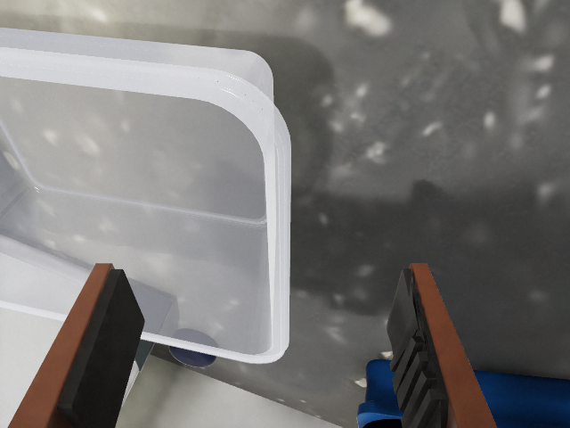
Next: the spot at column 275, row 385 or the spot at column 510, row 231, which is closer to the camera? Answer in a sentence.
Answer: In this photo, of the spot at column 275, row 385 and the spot at column 510, row 231, the one closer to the camera is the spot at column 510, row 231.
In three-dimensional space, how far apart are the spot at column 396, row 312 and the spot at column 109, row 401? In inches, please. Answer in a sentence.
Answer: distance from the spot at column 396, row 312 to the spot at column 109, row 401 is roughly 3.0 inches
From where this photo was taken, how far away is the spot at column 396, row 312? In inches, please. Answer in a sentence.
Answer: The estimated depth of the spot at column 396, row 312 from the camera is 4.4 inches.
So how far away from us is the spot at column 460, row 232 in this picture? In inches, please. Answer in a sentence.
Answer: The depth of the spot at column 460, row 232 is 6.5 inches.
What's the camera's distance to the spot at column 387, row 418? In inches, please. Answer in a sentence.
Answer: The spot at column 387, row 418 sits 8.6 inches from the camera.
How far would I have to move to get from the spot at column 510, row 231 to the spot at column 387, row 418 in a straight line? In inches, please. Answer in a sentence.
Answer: A straight line from the spot at column 510, row 231 to the spot at column 387, row 418 would be 4.8 inches long.
